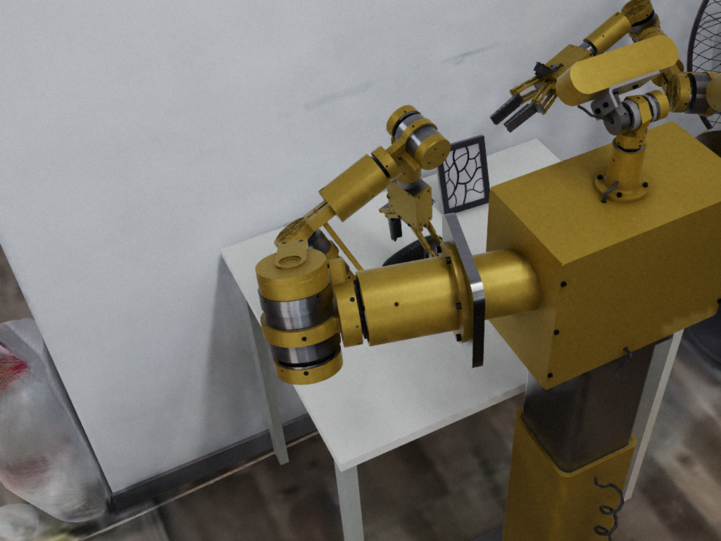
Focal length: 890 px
How far apart are the spot at pixel <415, 452> and the spot at pixel <586, 3> in real space, point to point in meters? 1.23
How far away does the spot at pixel <197, 489> sit from the point where this was shot in meters? 2.38
What's the camera depth reading for the spot at pixel <289, 470> in meters? 2.40
The spot at pixel <682, 235> is how far from the camera in meters? 1.17
Estimate the distance between the camera and the spot at pixel <279, 399>. Measure in meters. 2.36
Depth check: which is nearer the camera, the spot at pixel <586, 3> or the spot at pixel <415, 452>? spot at pixel <586, 3>
How far does the camera sit from the spot at pixel <691, 153> in meters? 1.23
Distance, the spot at pixel <289, 470> to the spot at pixel <279, 399> in meters? 0.20
